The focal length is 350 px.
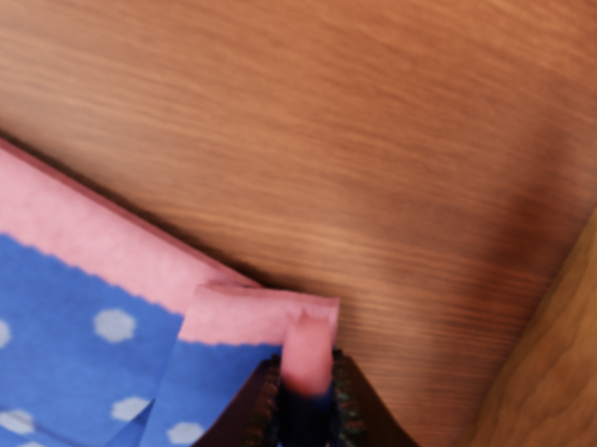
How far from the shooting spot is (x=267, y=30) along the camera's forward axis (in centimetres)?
8.1

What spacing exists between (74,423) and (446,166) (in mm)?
118

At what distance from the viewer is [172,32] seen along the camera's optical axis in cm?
7.8

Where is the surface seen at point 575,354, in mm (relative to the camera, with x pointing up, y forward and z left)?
(-41, 98, -85)

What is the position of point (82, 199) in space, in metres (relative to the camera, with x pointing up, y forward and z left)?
(0.004, 0.077, 0.044)

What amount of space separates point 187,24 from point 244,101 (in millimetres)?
18

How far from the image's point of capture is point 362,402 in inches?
2.48

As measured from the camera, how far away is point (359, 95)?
87mm

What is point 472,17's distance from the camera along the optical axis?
0.286 feet

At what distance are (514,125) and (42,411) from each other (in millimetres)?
142

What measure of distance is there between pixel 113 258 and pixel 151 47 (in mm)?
45

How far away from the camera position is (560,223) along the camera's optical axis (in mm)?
107

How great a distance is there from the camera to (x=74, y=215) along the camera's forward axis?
0.077 meters

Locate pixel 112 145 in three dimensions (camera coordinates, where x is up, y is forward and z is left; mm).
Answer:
(16, 81, 40)

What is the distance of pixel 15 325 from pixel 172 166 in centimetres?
5.0

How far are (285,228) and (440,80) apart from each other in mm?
54

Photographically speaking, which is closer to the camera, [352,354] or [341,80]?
[341,80]

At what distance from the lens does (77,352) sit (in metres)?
0.083

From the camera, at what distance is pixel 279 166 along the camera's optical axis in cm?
8.8
